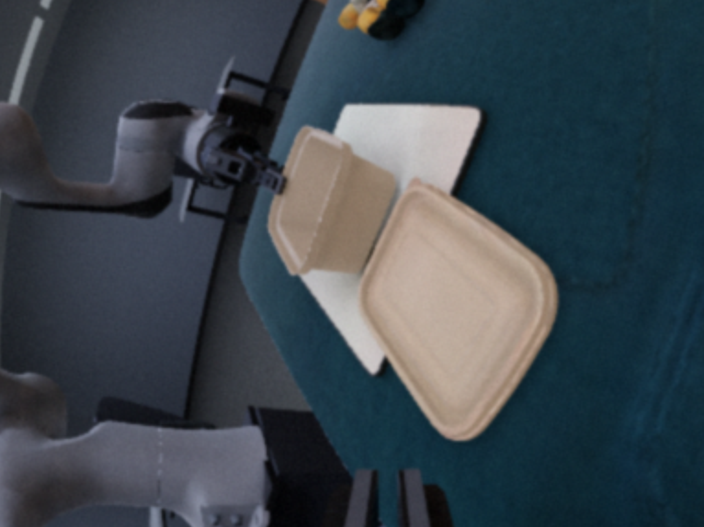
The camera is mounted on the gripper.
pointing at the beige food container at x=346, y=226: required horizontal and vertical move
left 0.036 m; up 0.091 m
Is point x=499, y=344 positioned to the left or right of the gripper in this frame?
right
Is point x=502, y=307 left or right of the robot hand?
right
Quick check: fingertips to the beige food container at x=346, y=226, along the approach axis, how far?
approximately 0.245 m
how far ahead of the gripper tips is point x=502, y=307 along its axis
approximately 0.120 m
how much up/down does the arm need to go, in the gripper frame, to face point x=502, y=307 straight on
up 0.044 m
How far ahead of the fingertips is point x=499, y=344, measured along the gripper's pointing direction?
approximately 0.117 m
